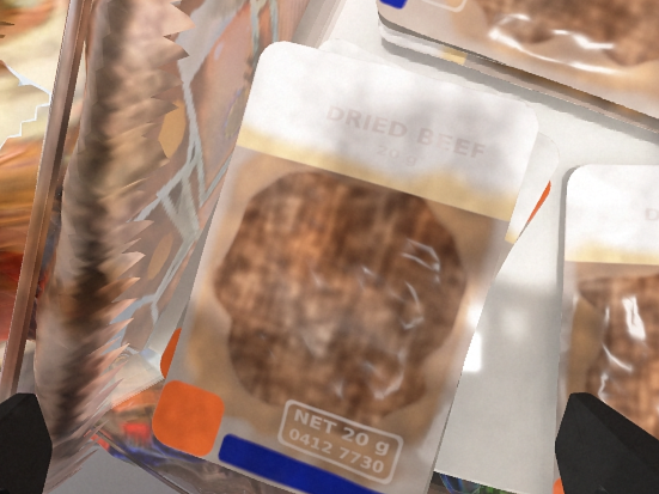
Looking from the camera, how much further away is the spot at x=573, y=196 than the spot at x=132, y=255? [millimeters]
71 millimeters, approximately.
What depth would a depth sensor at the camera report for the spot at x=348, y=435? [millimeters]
170 millimeters from the camera.
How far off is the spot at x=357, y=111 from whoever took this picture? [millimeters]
It's 176 millimeters away.
